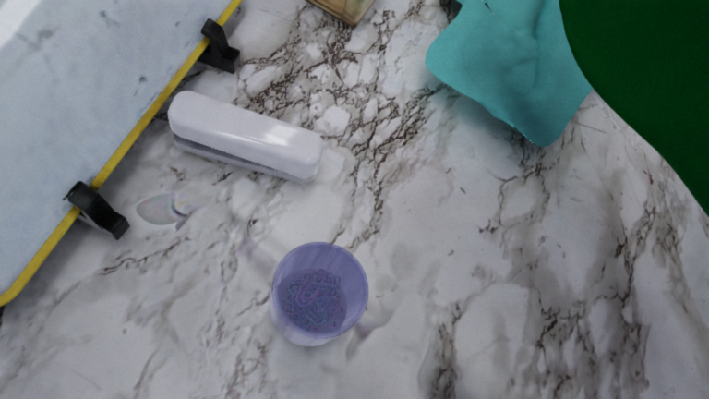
[request] What is the depth value of the spot at 488,258?
[reply] 36.7cm
[request] What is the depth value of the spot at 100,272?
[reply] 30.2cm
[request] What is the depth value of the spot at 155,292?
[reply] 30.5cm
[request] What is the depth value of the spot at 146,120?
[reply] 32.1cm
[request] What is the depth value of the spot at 224,308?
[reply] 31.0cm
[request] What is the depth value of the spot at 504,357?
[reply] 33.8cm
[request] From the camera, how far is the spot at 113,248?
[reply] 31.0cm
